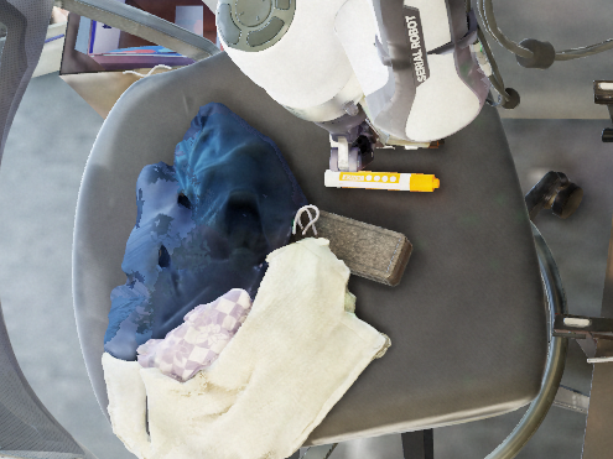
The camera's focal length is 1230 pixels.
The surface at (144, 202) has a depth from the camera of 129.6 cm.
The distance between the lens and the orange marker at pixel (332, 177) is 129.7 cm.
The camera's distance to the purple checkered cloth at pixel (223, 323) comes out to 118.2 cm.
Given the surface at (420, 24) and the cream cloth at pixel (261, 366), the farther one from the lens is the cream cloth at pixel (261, 366).
From the lens, the surface at (175, 335) is about 117.9 cm away.
The surface at (530, 118) is at a depth of 205.9 cm.
